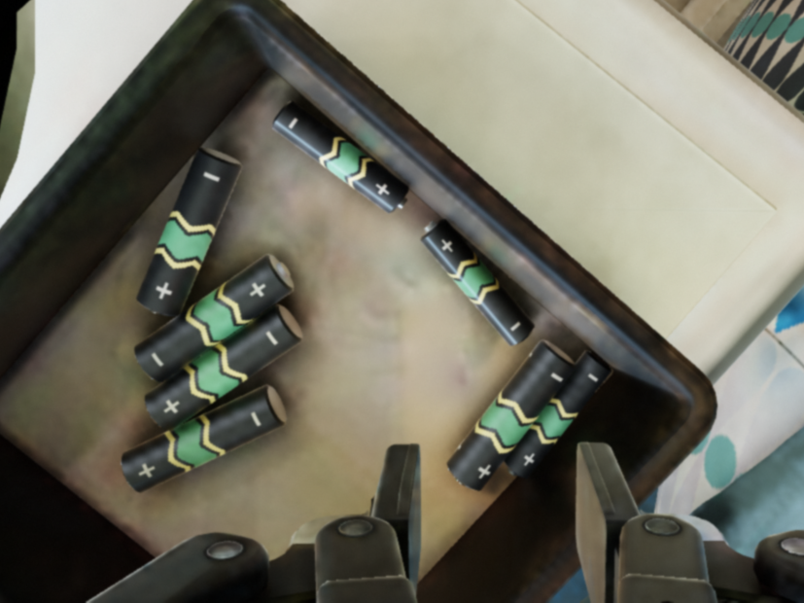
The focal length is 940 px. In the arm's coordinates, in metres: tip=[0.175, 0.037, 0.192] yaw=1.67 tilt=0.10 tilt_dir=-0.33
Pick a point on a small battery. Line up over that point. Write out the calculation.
Small battery: pixel (506, 317)
Where the gripper would land: (501, 334)
Error right in the picture ≈ 0.002 m
Error up in the picture ≈ 0.006 m
Picture right, in the arm's axes = (cos(yaw), sin(yaw)) = (cos(1.67), sin(1.67)) = (-0.099, 0.995)
Picture up, in the arm's axes = (-sin(yaw), cos(yaw)) = (-0.995, -0.099)
Move = error right × picture right + error up × picture up = 0.002 × (-0.099, 0.995) + 0.006 × (-0.995, -0.099) = (-0.006, 0.001) m
Target = tip + move = (0.175, 0.037) + (-0.006, 0.001) = (0.169, 0.038) m
Length of the move = √((-0.006)² + 0.001²) = 0.006 m
Already lined up (within 0.02 m)? 0.006 < 0.02, so yes
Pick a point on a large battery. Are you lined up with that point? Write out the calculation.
Large battery: pixel (238, 429)
Where the gripper would land: (501, 334)
Error right in the picture ≈ -0.075 m
Error up in the picture ≈ -0.025 m
Picture right, in the arm's axes = (cos(yaw), sin(yaw)) = (cos(1.67), sin(1.67)) = (-0.099, 0.995)
Picture up, in the arm's axes = (-sin(yaw), cos(yaw)) = (-0.995, -0.099)
Move = error right × picture right + error up × picture up = -0.075 × (-0.099, 0.995) + (-0.025) × (-0.995, -0.099) = (0.032, -0.072) m
Target = tip + move = (0.175, 0.037) + (0.032, -0.072) = (0.207, -0.035) m
Length of the move = √(0.032² + (-0.072)²) = 0.079 m
Lined up (within 0.02 m)? 0.079 ≥ 0.02, so no
